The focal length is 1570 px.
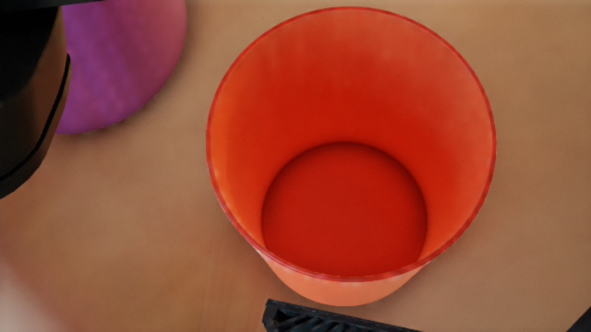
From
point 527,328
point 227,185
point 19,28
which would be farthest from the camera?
point 527,328

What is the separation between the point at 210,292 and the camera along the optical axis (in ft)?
1.57

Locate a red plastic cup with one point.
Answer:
[404, 156]

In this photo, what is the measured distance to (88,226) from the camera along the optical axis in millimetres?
485

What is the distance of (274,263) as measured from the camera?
0.41m

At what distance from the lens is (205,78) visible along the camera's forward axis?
1.639 feet

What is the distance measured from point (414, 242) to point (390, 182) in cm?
2.0

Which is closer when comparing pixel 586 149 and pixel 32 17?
pixel 32 17

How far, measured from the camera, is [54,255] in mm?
482

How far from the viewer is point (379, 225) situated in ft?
1.58

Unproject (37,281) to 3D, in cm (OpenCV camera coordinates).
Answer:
(-7.9, 3.5, 48.0)

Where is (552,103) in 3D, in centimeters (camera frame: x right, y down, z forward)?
(8.1, -2.0, 49.6)

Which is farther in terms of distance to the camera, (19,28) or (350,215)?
(350,215)

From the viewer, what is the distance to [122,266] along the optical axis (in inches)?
18.95

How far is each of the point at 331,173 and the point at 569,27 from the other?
9.2 centimetres

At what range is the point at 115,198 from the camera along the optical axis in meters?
0.49

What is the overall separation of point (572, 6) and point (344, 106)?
90mm

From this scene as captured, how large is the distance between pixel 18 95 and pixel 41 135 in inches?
0.49
